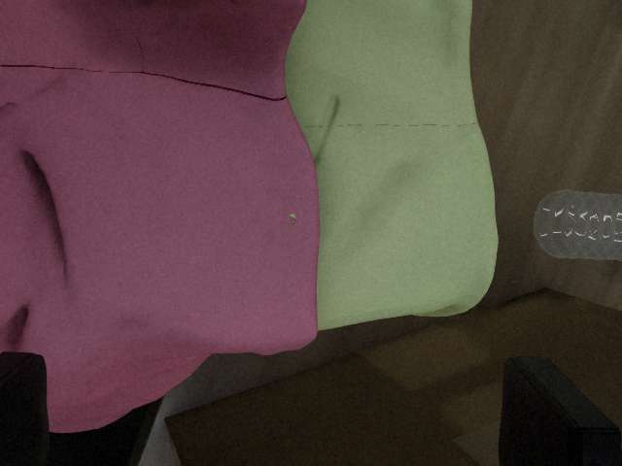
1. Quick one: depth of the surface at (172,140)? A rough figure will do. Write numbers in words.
Nineteen centimetres.
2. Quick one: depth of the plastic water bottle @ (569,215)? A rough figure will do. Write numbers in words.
Sixty centimetres.
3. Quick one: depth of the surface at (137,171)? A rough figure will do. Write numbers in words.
Nineteen centimetres.
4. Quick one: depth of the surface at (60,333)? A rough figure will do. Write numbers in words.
Eighteen centimetres.
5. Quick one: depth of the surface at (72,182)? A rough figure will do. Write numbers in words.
Eighteen centimetres.
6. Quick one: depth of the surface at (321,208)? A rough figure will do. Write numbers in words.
Twenty-two centimetres.
